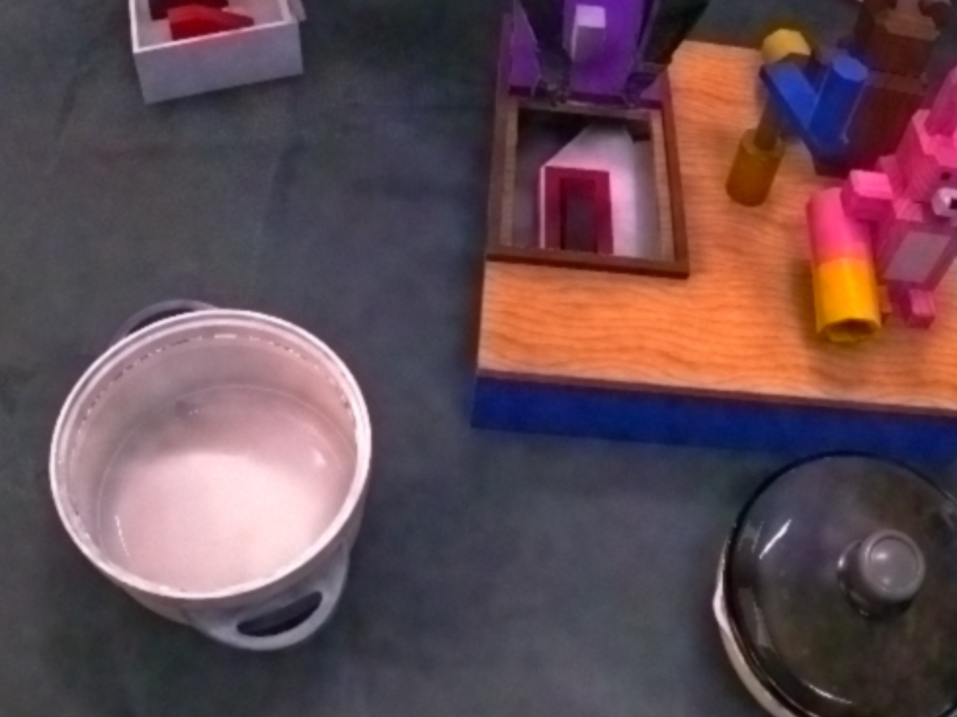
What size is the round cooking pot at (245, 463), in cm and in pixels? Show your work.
Actual span ~ 11.9 cm
Edge pixels: (171, 620), (249, 310)
Span in pixels = sqrt((249 - 171)**2 + (620 - 310)**2) = 320 px
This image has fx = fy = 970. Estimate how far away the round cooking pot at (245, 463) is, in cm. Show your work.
Distance from the camera = focal length * actual span / span in pixels = 970 * 11.9 / 320 = 36.1 cm
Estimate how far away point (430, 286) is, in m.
0.44
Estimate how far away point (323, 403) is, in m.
0.38
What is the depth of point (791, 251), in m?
0.40
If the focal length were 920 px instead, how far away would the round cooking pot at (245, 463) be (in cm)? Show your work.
Distance from the camera = focal length * actual span / span in pixels = 920 * 11.9 / 320 = 34.2 cm
